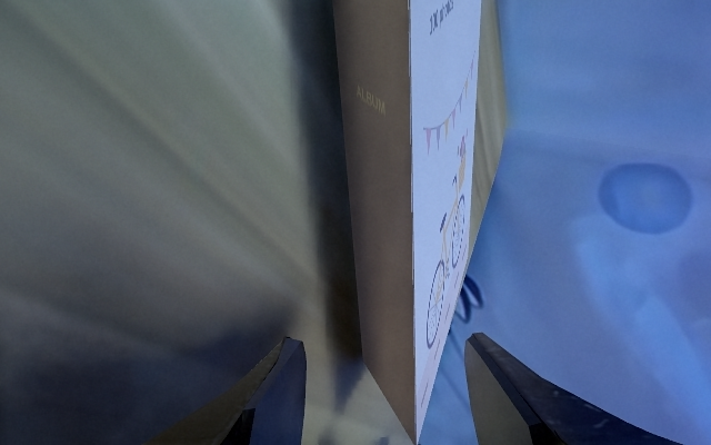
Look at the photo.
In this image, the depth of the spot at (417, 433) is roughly 0.207 m.
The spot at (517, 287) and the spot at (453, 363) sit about 0.078 m from each other.
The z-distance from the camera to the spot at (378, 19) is 0.138 m.
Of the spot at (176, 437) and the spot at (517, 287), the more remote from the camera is the spot at (517, 287).
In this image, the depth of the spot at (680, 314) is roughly 0.367 m.
